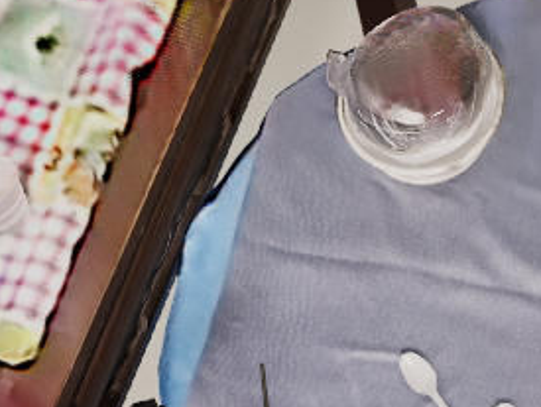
distance camera the clear plastic bag at x=400, y=61
Report lengths in feet. -> Approximately 6.5 ft
From the viewpoint of this shot, is pixel x=370, y=63 under 3 ft away? Return a boolean. -> False
the camera and pixel x=408, y=50 more than 3 ft apart? Return a boolean. -> True
What is the depth value of pixel x=457, y=34? Report lengths in feet. -> Approximately 6.6 ft
Give me the range from the camera to pixel x=482, y=97. Report lengths in feet. -> Approximately 6.6 ft
